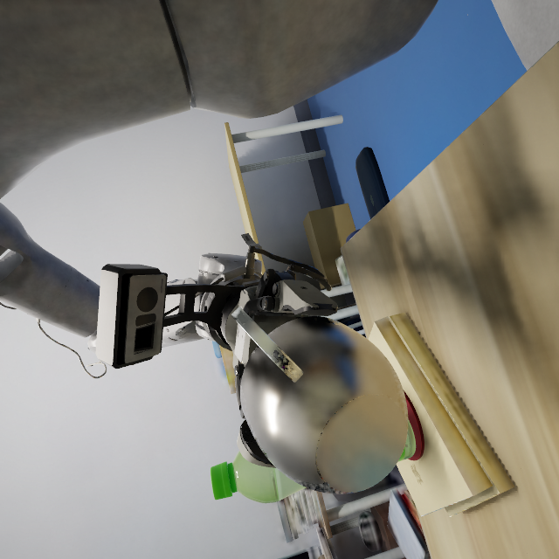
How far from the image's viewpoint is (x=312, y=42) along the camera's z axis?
0.205 m

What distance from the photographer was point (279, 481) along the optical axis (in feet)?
1.026

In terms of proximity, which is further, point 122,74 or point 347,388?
point 122,74

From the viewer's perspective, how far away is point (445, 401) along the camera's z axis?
324 mm

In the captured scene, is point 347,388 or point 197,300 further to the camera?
point 197,300

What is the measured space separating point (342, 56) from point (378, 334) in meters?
0.282

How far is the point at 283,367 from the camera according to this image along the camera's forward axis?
0.139m

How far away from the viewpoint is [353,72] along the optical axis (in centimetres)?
26.3

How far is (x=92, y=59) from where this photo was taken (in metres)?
0.177

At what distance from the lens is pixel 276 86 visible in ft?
0.754

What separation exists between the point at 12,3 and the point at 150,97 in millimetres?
76

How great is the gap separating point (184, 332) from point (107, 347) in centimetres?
20.3

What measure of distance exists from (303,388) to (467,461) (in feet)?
0.814

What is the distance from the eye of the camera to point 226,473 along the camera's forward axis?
0.325 meters

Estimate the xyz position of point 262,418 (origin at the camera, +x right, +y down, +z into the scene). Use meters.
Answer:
(-0.008, 0.063, 0.149)

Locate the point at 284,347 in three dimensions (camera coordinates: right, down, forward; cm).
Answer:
(0.2, 3.3, 16.0)

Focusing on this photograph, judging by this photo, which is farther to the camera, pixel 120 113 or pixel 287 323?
pixel 120 113
